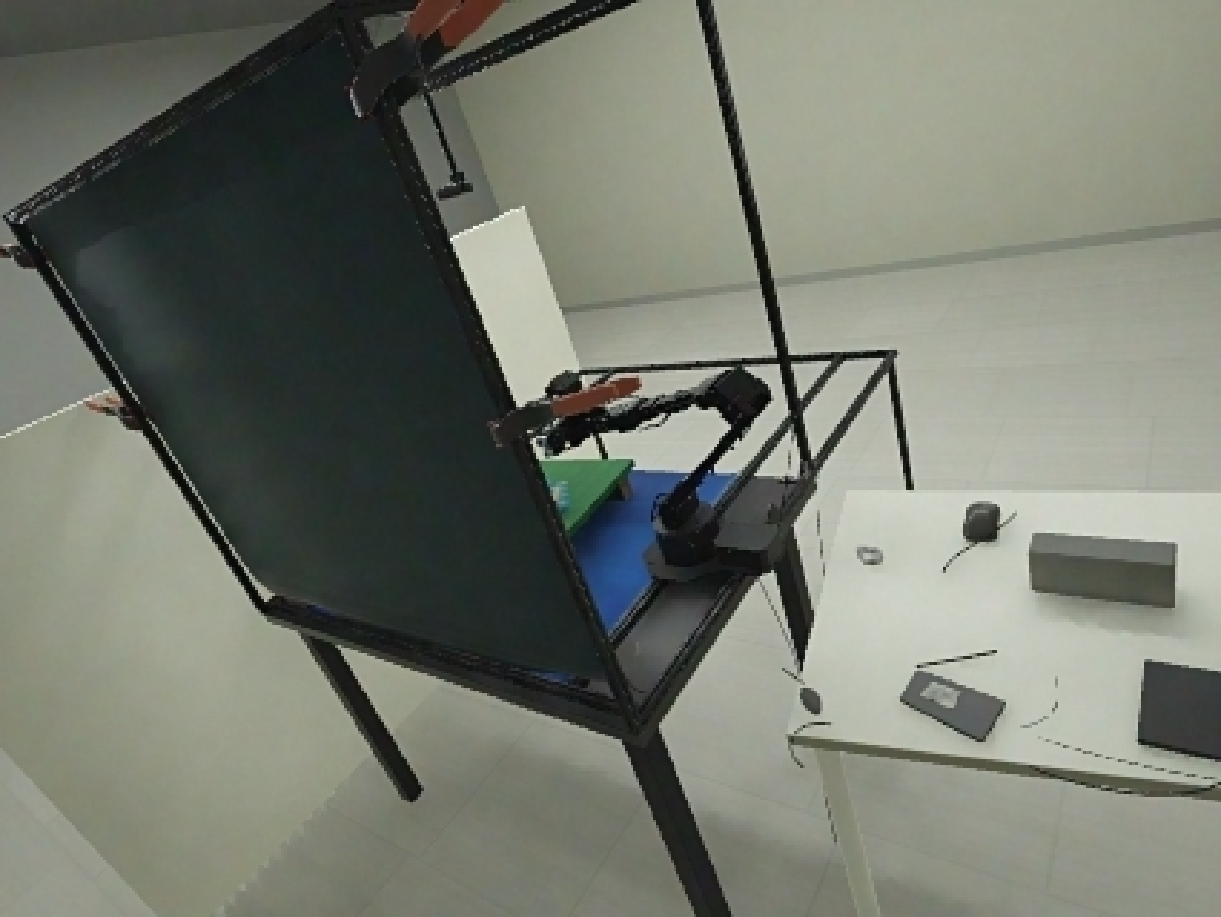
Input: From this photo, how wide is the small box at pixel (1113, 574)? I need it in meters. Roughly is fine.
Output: Measured across, the small box at pixel (1113, 574) comes to 0.1 metres.
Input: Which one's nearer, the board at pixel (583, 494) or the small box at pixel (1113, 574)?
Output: Comparing how far the board at pixel (583, 494) and the small box at pixel (1113, 574) are from the camera, the nearer is the small box.
